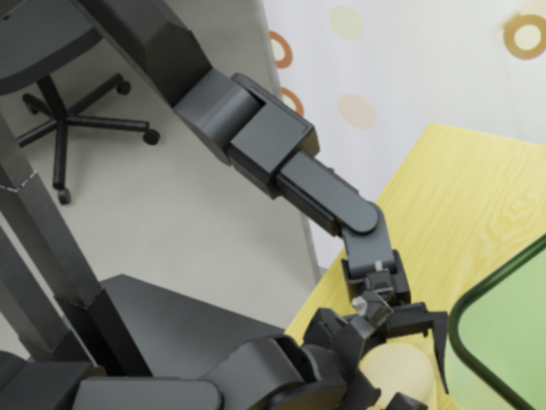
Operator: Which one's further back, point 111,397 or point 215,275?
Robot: Point 215,275.
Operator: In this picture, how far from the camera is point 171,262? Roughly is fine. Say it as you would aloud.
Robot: Two hundred eleven centimetres.
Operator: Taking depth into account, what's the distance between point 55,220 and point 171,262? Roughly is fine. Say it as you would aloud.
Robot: Ninety-nine centimetres.
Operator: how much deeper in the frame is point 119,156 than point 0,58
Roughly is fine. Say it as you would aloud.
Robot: Thirty-four centimetres.
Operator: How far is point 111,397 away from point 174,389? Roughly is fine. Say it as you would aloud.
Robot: Six centimetres.
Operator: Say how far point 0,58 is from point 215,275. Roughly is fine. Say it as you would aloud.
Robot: Ninety-three centimetres.
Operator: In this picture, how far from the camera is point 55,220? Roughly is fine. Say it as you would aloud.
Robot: One hundred thirteen centimetres.
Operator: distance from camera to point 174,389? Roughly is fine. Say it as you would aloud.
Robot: Sixty-four centimetres.
